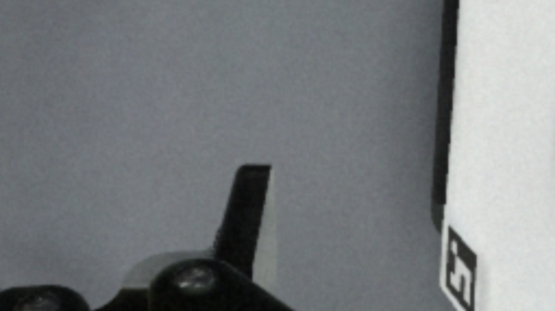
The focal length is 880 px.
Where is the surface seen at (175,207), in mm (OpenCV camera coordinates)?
(-36, 18, 312)

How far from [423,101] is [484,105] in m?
0.037

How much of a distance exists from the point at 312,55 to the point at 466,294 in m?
0.084

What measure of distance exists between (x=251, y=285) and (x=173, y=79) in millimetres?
190

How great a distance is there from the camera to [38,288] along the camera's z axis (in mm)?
111

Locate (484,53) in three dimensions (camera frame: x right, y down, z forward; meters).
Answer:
(0.051, -0.025, 0.212)

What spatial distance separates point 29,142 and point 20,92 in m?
0.020

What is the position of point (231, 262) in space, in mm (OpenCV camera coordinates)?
(-6, 15, 121)

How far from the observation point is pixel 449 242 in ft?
0.811

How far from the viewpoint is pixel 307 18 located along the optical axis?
25.9 centimetres

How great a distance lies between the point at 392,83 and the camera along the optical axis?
0.831ft

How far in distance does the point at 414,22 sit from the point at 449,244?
64 mm

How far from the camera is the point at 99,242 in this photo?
0.337 metres

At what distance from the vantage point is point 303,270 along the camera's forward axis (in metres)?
0.294

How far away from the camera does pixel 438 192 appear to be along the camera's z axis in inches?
9.70

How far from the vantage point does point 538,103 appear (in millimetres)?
189

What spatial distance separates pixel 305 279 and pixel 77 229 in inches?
3.84

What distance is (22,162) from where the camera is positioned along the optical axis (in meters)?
0.341
